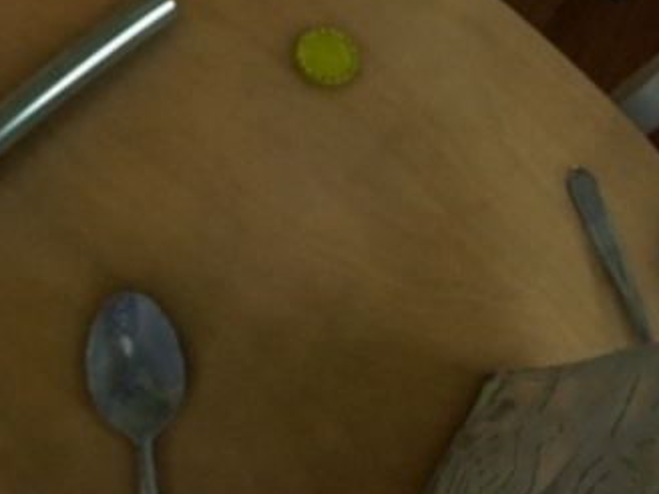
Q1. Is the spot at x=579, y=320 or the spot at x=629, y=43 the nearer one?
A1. The spot at x=579, y=320

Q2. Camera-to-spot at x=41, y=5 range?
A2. ~0.277 meters

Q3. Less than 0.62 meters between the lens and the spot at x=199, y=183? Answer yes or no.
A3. Yes

